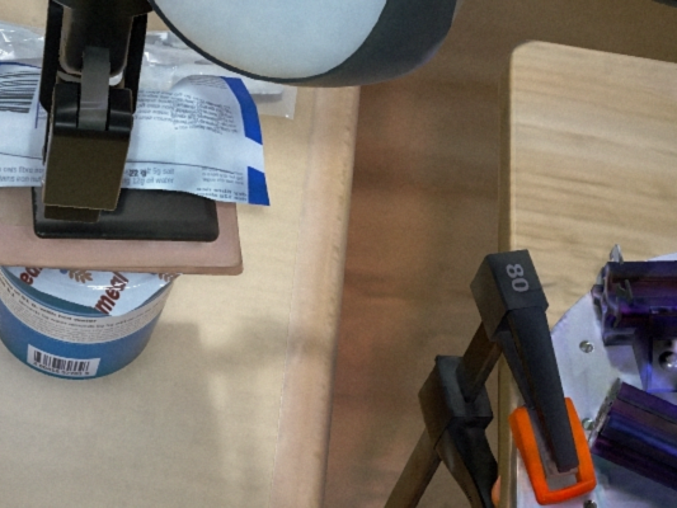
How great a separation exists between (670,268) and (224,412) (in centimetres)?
20.9

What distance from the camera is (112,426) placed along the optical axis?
892mm

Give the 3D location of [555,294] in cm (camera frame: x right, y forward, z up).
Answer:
(9.9, 96.2, -1.8)

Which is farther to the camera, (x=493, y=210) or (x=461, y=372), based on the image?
(x=493, y=210)

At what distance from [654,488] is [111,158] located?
30.6cm

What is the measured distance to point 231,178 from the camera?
81.4cm

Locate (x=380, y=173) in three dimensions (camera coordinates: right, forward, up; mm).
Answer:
(40, 1985, 76)

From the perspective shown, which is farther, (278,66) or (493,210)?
(493,210)

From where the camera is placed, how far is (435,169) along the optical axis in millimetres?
2001

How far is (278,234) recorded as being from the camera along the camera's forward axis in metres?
0.966

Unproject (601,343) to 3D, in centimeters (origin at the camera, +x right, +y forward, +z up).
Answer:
(11.7, 93.8, -4.0)

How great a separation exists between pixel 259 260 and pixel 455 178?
1.058m

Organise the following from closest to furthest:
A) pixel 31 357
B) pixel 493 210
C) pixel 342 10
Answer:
1. pixel 342 10
2. pixel 31 357
3. pixel 493 210

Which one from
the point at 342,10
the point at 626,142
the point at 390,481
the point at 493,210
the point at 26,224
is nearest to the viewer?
the point at 342,10

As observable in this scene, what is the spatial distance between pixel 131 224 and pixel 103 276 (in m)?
0.023

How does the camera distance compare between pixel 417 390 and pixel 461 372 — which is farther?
pixel 417 390

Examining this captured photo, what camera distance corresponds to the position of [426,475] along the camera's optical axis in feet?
3.448

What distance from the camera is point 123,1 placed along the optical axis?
0.709m

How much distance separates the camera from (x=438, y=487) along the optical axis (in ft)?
5.931

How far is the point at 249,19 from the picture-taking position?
1.742ft

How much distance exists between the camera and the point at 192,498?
881mm

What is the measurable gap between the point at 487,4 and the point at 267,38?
162.2 centimetres

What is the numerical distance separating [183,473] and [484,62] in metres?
1.254
